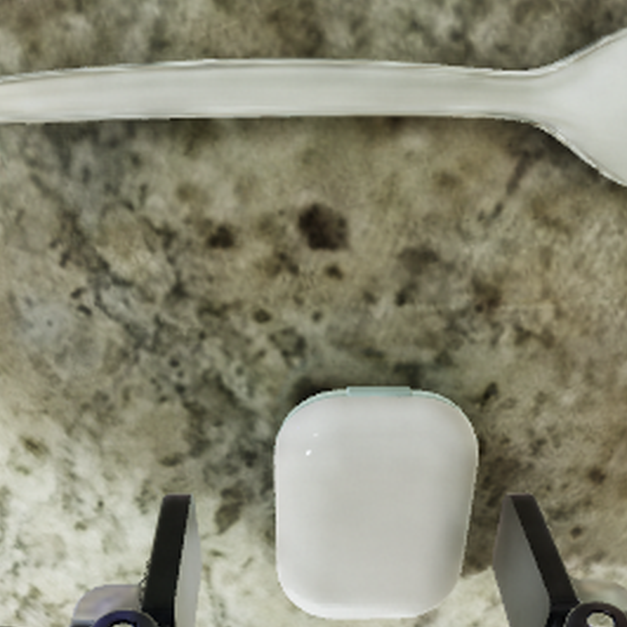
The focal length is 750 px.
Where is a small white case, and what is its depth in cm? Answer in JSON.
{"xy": [342, 453], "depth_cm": 15.1}
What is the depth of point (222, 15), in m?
0.136
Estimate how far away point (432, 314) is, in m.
0.161
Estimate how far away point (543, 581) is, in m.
0.127
